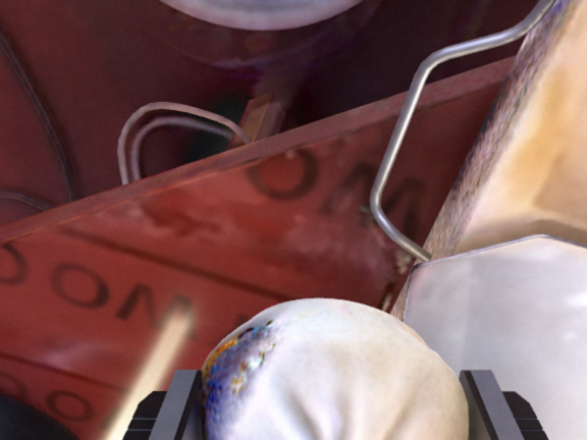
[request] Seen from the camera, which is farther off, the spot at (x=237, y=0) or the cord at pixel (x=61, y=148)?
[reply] The cord at pixel (x=61, y=148)
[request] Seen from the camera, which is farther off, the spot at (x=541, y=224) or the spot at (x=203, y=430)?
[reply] The spot at (x=541, y=224)
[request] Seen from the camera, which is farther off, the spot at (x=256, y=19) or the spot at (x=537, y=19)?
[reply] The spot at (x=256, y=19)
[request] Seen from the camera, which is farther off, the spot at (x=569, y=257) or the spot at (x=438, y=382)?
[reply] The spot at (x=569, y=257)
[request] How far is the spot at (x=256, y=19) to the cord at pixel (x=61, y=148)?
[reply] 18.3 inches
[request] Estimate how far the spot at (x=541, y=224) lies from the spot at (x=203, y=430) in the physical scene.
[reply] 4.5 inches
